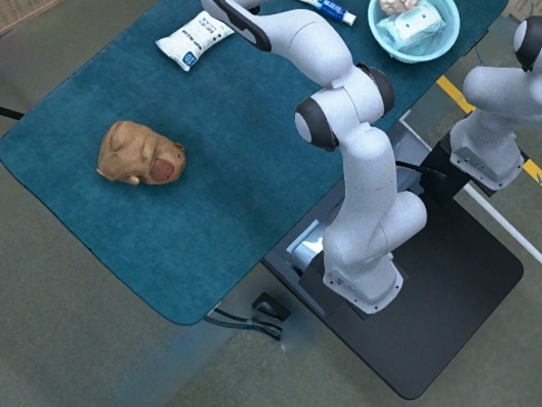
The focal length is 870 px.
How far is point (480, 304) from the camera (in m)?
2.91
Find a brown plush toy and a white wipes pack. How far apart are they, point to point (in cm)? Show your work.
Brown plush toy: pixel (131, 155), depth ≈ 219.4 cm
White wipes pack: pixel (196, 35), depth ≈ 239.6 cm
Offset across the image ≈ 36.0 cm
Depth offset = 239.6 − 219.4 = 20.2 cm
Straight-line distance = √(offset across the image² + depth offset²) = √(36.0² + 20.2²) = 41.3 cm
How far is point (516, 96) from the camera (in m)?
1.94
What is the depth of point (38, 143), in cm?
228.2
